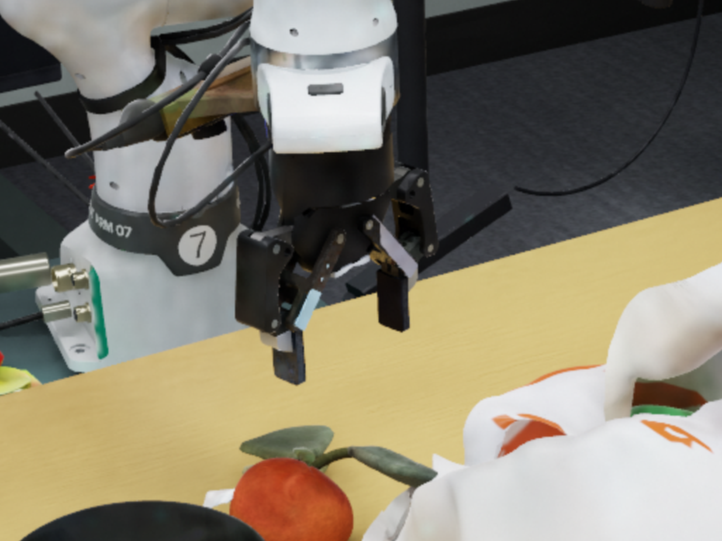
1. which one closer to camera, point [237, 513] or point [34, 355]?
Point [237, 513]
2. From the camera, how far is point [141, 244]? Measure in metres.
2.58 m
3. What's the z-distance of point [38, 510] from the camera? Measure in metres.
2.25 m
4. How far does the camera sit from point [688, 407]? Measure in metres.
2.24 m
